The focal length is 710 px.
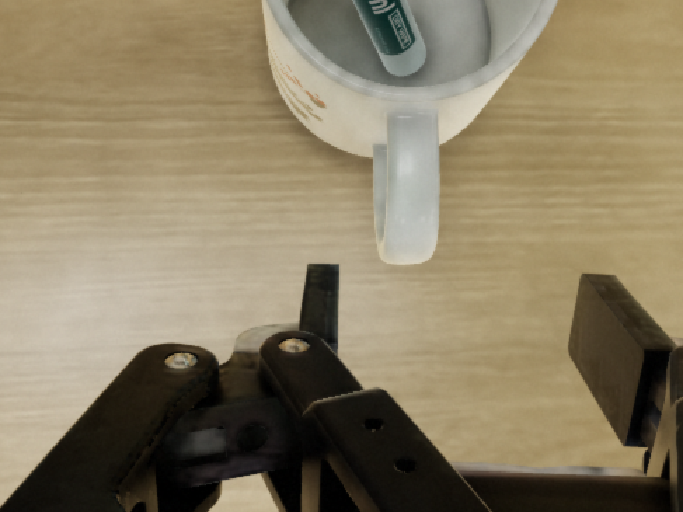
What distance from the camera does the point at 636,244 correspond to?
309mm

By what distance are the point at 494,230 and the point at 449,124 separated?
0.075 metres

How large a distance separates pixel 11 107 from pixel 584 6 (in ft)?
0.814

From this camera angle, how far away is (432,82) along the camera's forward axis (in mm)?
300

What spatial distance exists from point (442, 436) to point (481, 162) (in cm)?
12.0

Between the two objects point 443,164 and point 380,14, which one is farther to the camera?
point 443,164

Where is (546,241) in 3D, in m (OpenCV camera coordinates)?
(0.088, -0.006, 0.308)

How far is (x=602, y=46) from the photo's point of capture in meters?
0.307

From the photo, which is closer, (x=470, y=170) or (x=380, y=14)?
(x=380, y=14)

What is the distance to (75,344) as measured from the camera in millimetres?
305

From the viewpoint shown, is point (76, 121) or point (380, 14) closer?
point (380, 14)

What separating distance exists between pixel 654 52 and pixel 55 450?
297 mm

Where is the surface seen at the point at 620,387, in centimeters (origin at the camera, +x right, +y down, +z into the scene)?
(5.5, 2.6, 14.0)

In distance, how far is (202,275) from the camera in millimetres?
306

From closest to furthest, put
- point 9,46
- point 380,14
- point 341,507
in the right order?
point 341,507 → point 380,14 → point 9,46

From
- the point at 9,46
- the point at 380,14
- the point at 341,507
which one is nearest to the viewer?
the point at 341,507

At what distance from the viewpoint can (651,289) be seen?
0.309 m

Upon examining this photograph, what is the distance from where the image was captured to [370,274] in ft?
1.007

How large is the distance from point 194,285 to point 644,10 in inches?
8.88

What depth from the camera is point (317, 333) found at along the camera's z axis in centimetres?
13.1

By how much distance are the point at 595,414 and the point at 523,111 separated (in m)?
0.135

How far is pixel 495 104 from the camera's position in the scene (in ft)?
1.006

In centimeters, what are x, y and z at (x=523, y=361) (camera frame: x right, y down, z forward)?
(7.9, 4.6, 30.9)
